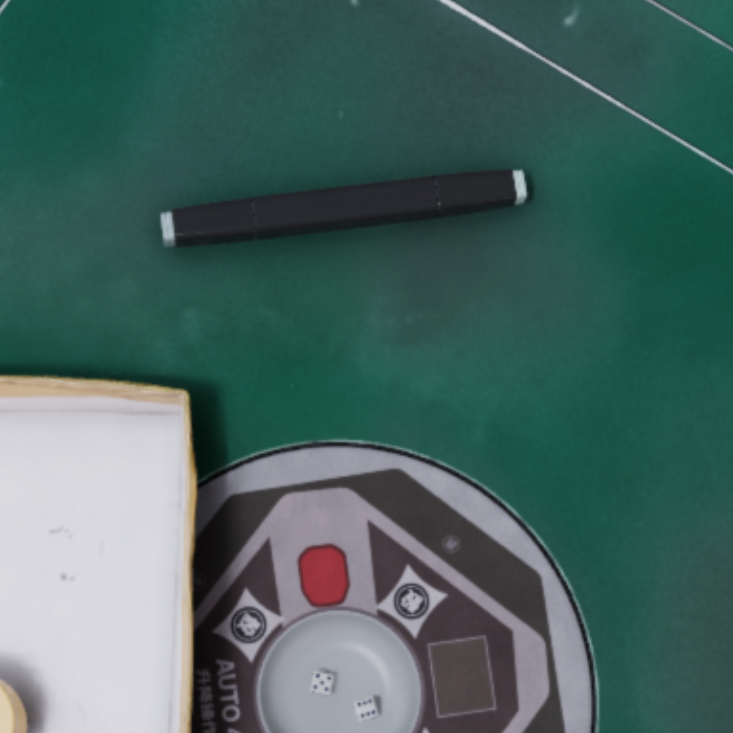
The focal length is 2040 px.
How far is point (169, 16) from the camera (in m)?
0.86
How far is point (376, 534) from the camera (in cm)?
80.1
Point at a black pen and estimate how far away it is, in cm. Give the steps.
Position in the image: (289, 213)
Edges: (254, 218), (436, 196)
Size in the image = √((436 − 254)² + (218 − 196)²) = 183 px
Physical size ≈ 7.4 cm
Depth = focal length × physical size ÷ size in the image = 2040 × 7.4 ÷ 183 = 82.5 cm
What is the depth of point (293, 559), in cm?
79.7
